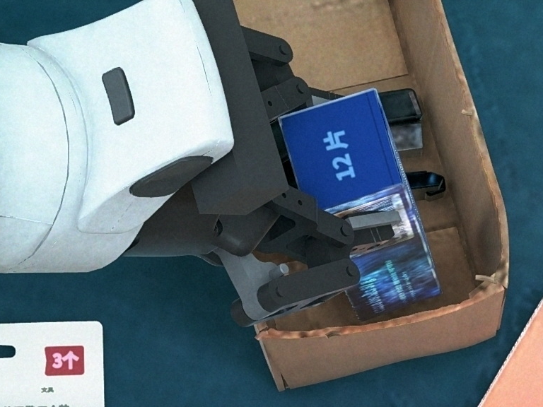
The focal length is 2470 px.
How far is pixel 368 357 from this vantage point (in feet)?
4.179

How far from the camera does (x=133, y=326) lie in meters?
1.331

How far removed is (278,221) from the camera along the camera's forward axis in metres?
1.050

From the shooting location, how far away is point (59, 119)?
0.917 metres

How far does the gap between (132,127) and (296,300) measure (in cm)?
13.5

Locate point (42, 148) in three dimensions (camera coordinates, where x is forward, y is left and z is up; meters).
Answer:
(0.911, 0.085, 0.020)

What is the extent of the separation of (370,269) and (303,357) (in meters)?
0.088

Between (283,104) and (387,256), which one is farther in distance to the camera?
(387,256)

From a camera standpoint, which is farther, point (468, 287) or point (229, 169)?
point (468, 287)

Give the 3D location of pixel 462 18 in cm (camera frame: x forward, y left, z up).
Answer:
(137.1, -10.6, 10.3)

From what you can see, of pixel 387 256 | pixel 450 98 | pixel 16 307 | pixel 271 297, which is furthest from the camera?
pixel 16 307

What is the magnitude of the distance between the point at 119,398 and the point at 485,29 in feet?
0.944

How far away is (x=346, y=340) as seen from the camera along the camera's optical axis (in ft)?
3.920

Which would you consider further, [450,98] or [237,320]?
[450,98]

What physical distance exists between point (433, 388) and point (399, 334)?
12.1cm

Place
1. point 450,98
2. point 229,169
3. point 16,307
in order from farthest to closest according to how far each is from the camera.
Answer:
point 16,307
point 450,98
point 229,169

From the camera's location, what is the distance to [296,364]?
1.252 metres

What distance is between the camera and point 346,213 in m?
1.068

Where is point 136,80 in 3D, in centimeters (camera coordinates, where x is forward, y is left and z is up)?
(92.0, 5.0, 4.6)

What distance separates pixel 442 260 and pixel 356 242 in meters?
0.268

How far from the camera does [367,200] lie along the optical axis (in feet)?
3.477

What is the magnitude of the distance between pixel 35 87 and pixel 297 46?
456 mm

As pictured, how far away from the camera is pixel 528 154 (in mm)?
1351
